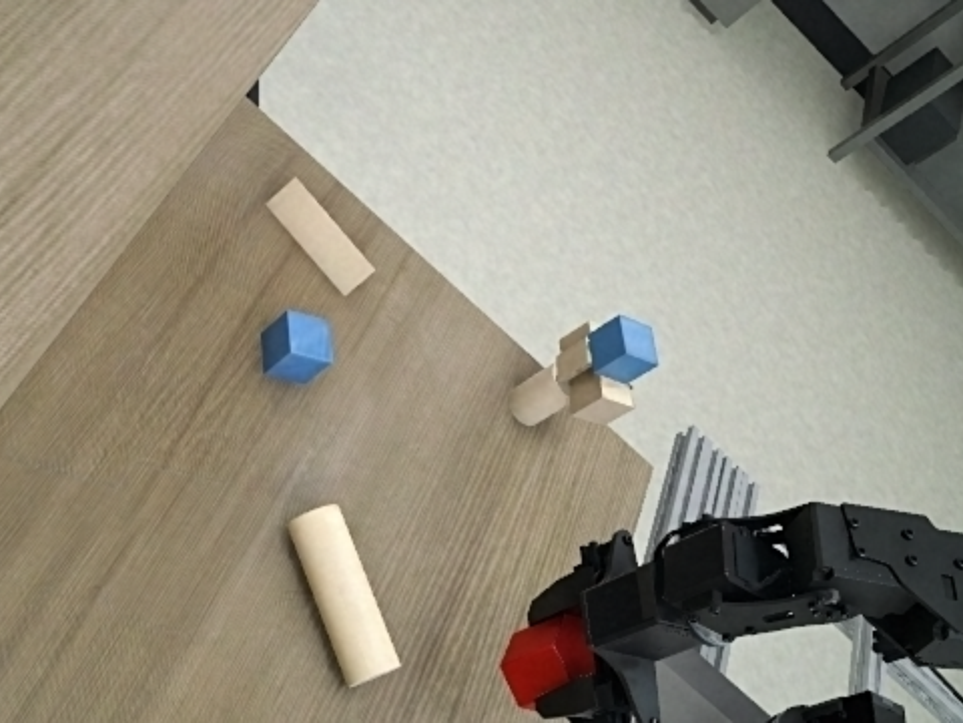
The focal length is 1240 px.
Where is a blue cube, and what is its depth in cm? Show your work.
Location: (622, 354)
Edges: (616, 315), (628, 383)
Span in the image = √((628 - 616)² + (383 - 315)²) = 69 px
Physical span ≈ 4.7 cm
Depth = focal length · physical span / span in the image = 1240 · 4.7 / 69 = 84.5 cm
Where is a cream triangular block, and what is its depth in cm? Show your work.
Location: (342, 260)
Edges: (280, 190), (359, 283)
Span in the image = √((359 - 280)² + (283 - 190)²) = 122 px
Physical span ≈ 7.9 cm
Depth = focal length · physical span / span in the image = 1240 · 7.9 / 122 = 80.3 cm
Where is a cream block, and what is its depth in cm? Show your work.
Location: (574, 346)
Edges: (568, 333), (613, 420)
Span in the image = √((613 - 568)² + (420 - 333)²) = 98 px
Physical span ≈ 6.7 cm
Depth = focal length · physical span / span in the image = 1240 · 6.7 / 98 = 84.8 cm
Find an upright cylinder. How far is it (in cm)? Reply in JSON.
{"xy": [532, 406], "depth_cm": 84.7}
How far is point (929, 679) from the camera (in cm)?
108.0
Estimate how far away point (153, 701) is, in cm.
60.2
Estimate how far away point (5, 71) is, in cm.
54.0
